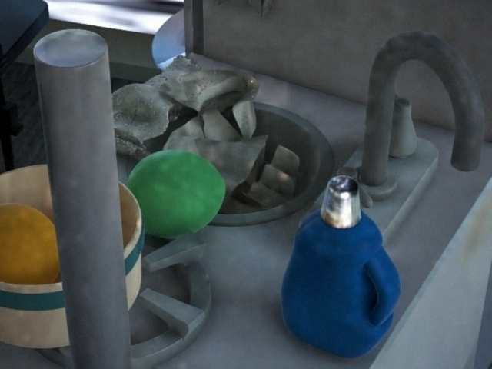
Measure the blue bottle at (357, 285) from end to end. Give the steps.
True size ≈ 7.3 cm
Edge pixels: (287, 265), (398, 297)
Size in pixels = √((398 − 287)² + (297 − 265)²) = 116 px
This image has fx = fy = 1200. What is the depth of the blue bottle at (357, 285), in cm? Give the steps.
Distance from the camera = focal length × true size ÷ size in pixels = 1200 × 7.3 ÷ 116 = 75.5 cm
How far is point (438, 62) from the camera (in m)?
0.777
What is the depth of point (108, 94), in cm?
41.9
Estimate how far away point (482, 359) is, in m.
1.240
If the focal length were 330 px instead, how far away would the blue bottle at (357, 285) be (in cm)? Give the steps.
Distance from the camera = focal length × true size ÷ size in pixels = 330 × 7.3 ÷ 116 = 20.8 cm
